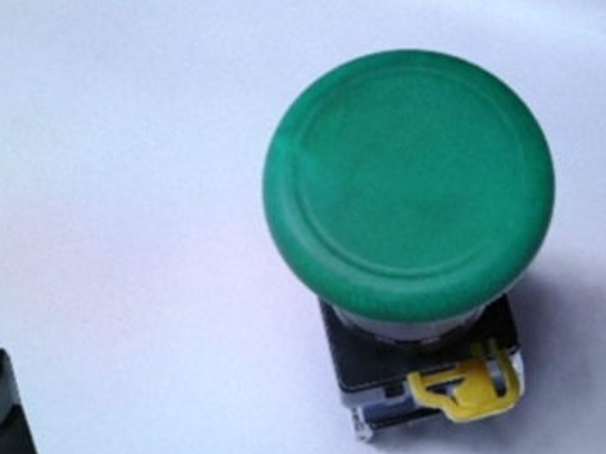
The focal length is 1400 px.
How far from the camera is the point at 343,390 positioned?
0.212m

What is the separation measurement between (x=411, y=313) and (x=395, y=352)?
3.9 cm

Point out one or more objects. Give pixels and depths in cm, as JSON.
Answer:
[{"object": "green button", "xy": [375, 157], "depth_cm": 17.8}]

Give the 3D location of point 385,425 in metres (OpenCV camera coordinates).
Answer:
(0.013, 0.032, 0.228)

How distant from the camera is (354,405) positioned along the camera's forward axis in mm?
220

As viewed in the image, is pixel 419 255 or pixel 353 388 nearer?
pixel 419 255

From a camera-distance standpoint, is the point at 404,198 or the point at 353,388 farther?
the point at 353,388

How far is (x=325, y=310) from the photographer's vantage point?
0.214m

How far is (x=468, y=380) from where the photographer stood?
20.9 cm

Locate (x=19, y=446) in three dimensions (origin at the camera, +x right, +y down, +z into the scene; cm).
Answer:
(-2.5, 2.0, 12.9)

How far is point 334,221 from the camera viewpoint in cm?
17.6

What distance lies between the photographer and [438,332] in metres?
0.201

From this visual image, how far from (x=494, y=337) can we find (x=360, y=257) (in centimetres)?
4.5

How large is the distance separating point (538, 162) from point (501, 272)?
0.61 inches

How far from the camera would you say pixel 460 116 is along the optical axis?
7.08 inches

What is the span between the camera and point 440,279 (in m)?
0.172
